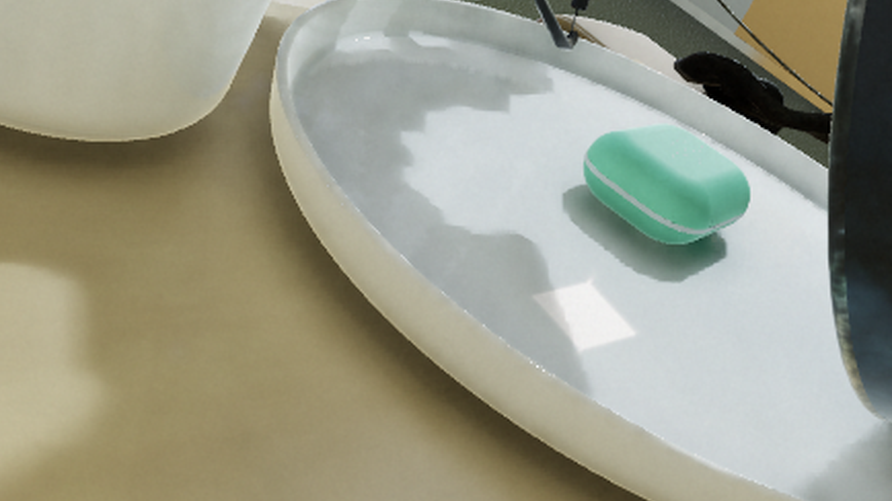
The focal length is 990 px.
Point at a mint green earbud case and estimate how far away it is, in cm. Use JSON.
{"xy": [662, 169], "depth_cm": 28.8}
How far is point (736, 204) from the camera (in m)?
0.309
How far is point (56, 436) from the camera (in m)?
0.151
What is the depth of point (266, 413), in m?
0.175
